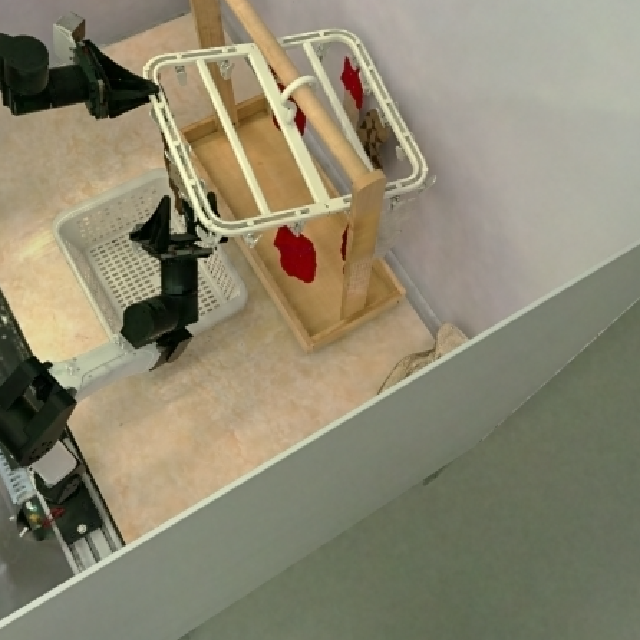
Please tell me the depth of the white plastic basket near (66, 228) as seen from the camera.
~1.57 meters
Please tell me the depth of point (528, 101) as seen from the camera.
~1.02 meters
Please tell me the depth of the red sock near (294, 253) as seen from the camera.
~1.31 meters
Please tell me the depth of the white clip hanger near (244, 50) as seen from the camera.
~1.27 meters
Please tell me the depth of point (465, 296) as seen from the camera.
~1.49 meters
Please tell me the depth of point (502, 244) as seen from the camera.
~1.27 meters
